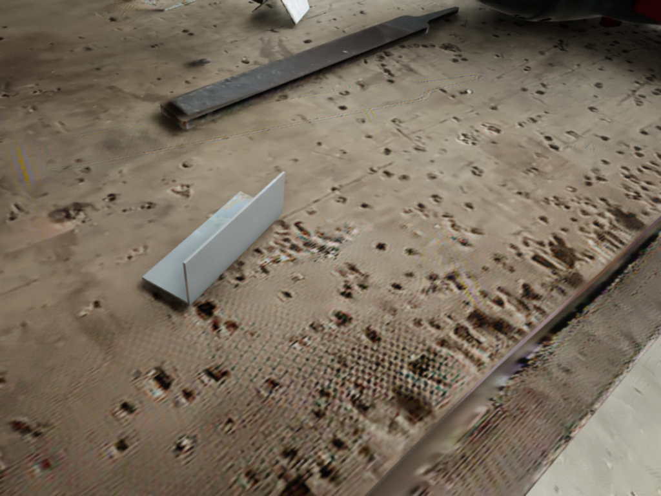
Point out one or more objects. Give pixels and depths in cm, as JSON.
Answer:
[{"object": "small silver metal bracket", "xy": [220, 233], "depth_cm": 15.3}, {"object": "grey metal file", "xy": [292, 72], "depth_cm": 24.6}]

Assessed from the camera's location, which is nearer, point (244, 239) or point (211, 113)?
point (244, 239)

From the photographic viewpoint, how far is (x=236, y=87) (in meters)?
0.232

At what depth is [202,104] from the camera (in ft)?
0.723

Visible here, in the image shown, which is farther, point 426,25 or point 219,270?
point 426,25

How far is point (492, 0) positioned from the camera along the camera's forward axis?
0.309 metres

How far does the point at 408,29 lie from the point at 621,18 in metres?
0.128

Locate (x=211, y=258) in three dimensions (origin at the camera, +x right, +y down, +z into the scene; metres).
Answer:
(-0.033, 0.003, 0.154)

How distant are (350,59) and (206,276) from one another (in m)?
0.151

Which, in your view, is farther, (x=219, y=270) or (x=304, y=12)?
(x=304, y=12)

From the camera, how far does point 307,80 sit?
0.249m

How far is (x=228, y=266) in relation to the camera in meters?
0.166

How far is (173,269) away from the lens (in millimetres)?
162

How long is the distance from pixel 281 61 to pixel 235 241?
12.1 centimetres

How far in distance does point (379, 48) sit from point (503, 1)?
0.085 meters

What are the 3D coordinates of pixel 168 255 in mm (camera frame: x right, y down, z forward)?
(-48, 2, 166)

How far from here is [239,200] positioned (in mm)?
187

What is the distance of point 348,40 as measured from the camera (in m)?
0.274
